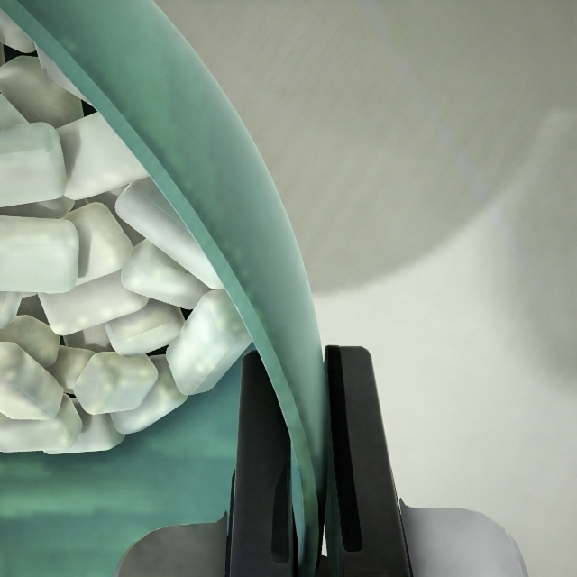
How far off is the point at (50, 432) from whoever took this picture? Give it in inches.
5.9 in
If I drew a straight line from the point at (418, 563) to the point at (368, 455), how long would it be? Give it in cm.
1.3 cm
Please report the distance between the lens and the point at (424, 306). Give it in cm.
21.7 cm
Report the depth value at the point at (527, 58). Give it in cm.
16.9 cm
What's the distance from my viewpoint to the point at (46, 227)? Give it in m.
0.117 m
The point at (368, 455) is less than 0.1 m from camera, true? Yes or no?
yes
